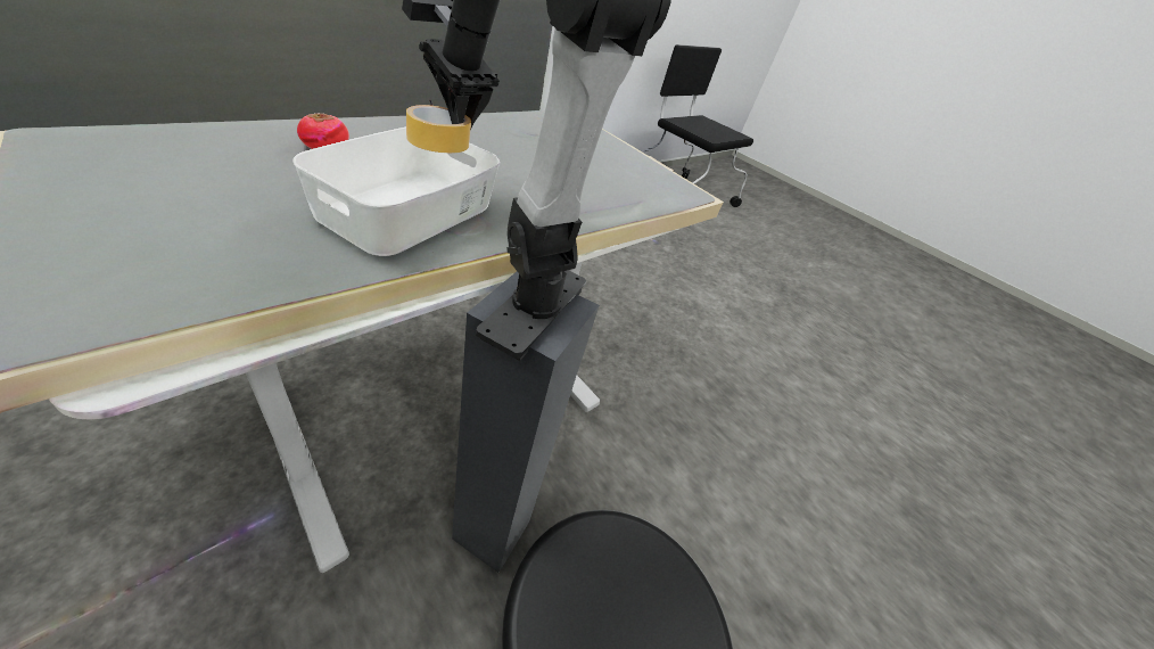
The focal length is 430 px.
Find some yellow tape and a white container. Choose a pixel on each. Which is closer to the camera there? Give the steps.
Yellow tape: pixel (433, 130), depth ≈ 62.1 cm
White container: pixel (394, 197), depth ≈ 77.0 cm
Comparison: 62.1 < 77.0
Answer: yellow tape
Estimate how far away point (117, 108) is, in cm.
124.0
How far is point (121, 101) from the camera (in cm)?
123.7
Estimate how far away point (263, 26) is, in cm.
133.0
